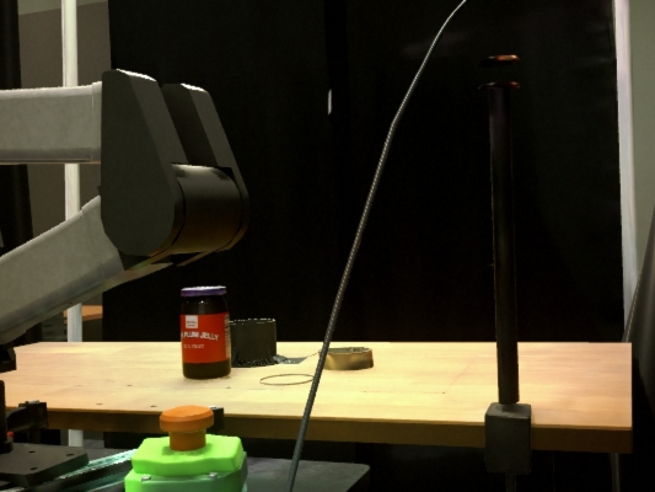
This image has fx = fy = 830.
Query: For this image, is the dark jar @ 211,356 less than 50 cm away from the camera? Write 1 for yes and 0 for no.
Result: 0
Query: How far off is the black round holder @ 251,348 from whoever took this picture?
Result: 131.0 cm.
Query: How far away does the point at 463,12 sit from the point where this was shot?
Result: 170.3 cm.
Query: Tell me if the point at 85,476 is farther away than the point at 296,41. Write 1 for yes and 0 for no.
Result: 0
